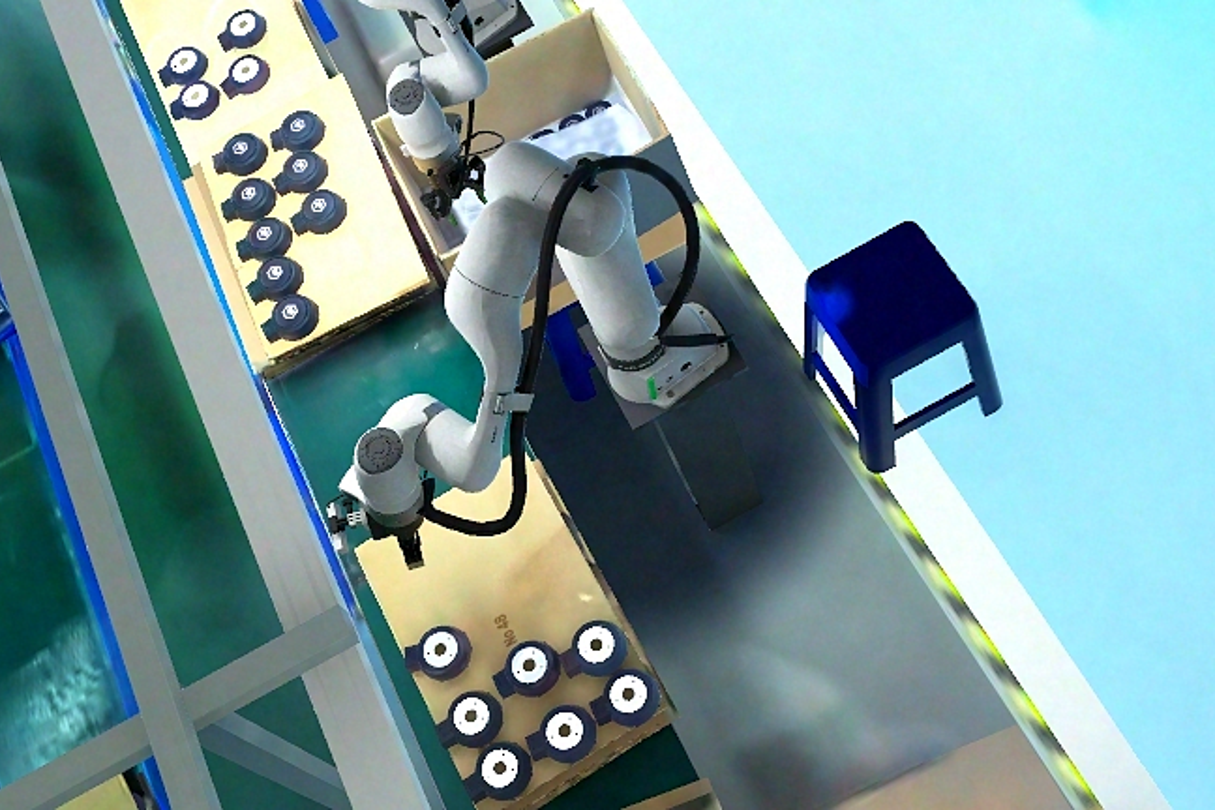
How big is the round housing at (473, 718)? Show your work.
Real size ~ 11.7 cm
Edge pixels: (444, 748), (494, 698)
Size in pixels = sqrt((494 - 444)**2 + (748 - 698)**2) = 71 px
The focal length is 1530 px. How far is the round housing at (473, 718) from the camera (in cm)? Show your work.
Depth = focal length * real size / size in pixels = 1530 * 11.7 / 71 = 252.1 cm
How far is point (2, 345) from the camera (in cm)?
322.2
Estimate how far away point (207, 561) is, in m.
2.879
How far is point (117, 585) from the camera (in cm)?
171.2
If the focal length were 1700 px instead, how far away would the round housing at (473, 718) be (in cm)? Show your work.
Depth = focal length * real size / size in pixels = 1700 * 11.7 / 71 = 280.1 cm
